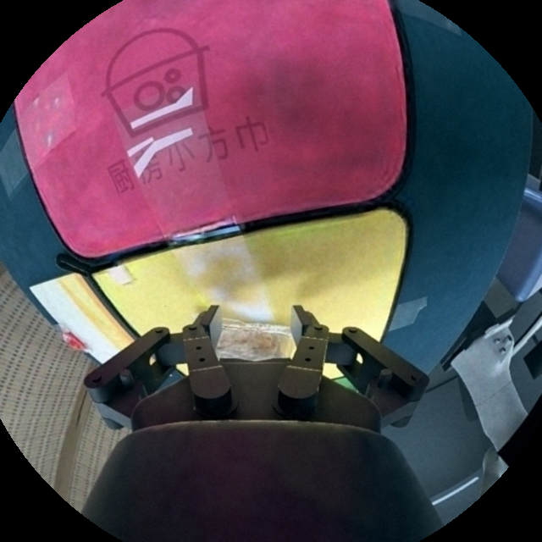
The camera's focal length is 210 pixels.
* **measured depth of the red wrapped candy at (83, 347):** 0.22 meters
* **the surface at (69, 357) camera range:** 0.38 meters
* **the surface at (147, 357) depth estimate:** 0.08 meters
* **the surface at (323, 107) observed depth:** 0.09 meters
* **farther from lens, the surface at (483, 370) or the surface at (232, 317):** the surface at (483, 370)
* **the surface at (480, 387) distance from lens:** 0.25 meters
